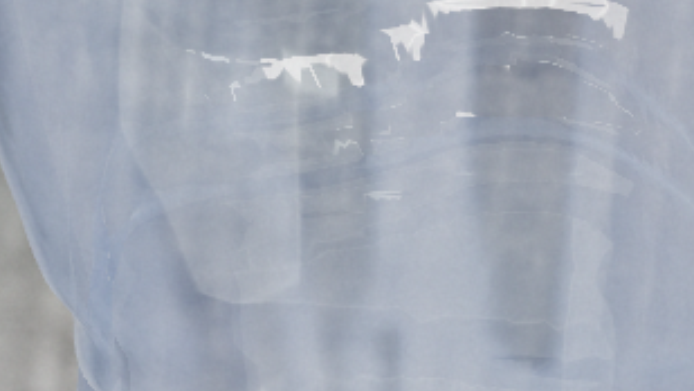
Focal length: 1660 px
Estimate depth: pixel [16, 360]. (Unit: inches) 9.7
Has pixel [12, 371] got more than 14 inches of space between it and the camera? no
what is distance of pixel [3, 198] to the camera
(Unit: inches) 9.4
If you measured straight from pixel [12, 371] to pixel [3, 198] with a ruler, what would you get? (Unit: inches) 1.0
